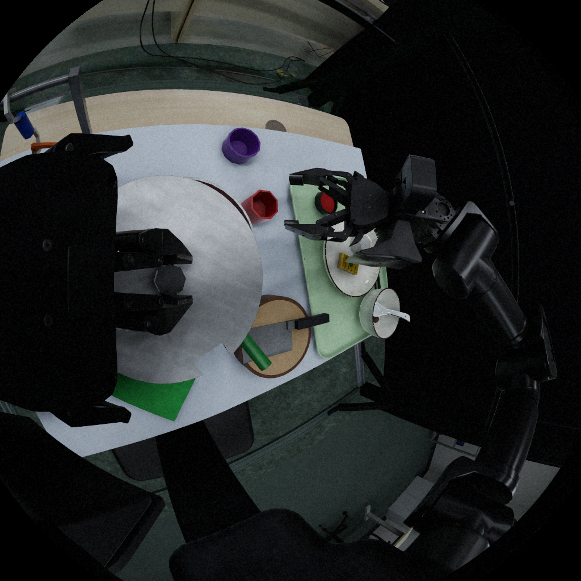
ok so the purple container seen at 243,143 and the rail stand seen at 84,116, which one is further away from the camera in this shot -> the purple container
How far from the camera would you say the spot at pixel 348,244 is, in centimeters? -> roughly 50.1 cm
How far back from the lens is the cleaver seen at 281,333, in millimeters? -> roughly 386 mm
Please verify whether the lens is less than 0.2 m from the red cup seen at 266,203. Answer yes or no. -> no
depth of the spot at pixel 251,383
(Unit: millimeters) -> roughly 402 mm
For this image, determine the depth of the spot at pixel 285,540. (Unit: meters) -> roughly 0.157 m
